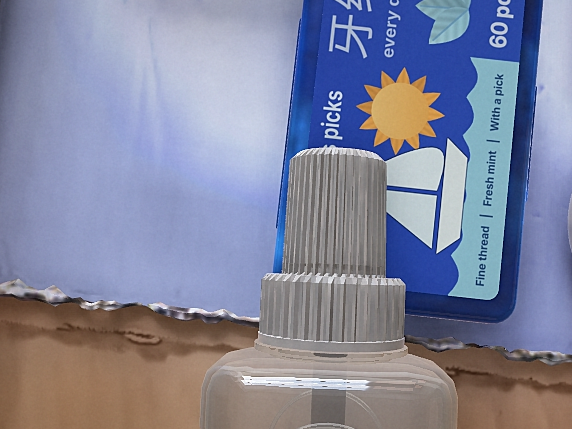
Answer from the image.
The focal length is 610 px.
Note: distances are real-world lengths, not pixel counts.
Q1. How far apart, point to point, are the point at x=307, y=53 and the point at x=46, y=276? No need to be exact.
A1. 9 centimeters

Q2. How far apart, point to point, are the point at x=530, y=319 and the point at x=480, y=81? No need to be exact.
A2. 7 centimeters

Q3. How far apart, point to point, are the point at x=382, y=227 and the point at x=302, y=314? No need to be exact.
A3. 2 centimeters

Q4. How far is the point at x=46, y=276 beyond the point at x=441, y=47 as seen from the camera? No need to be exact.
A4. 3 centimeters

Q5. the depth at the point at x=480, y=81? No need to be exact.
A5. 14 centimeters

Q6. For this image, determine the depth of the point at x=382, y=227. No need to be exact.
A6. 10 centimeters

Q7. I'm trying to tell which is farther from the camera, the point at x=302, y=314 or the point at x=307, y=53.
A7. The point at x=307, y=53

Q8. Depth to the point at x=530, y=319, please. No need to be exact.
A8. 16 centimeters

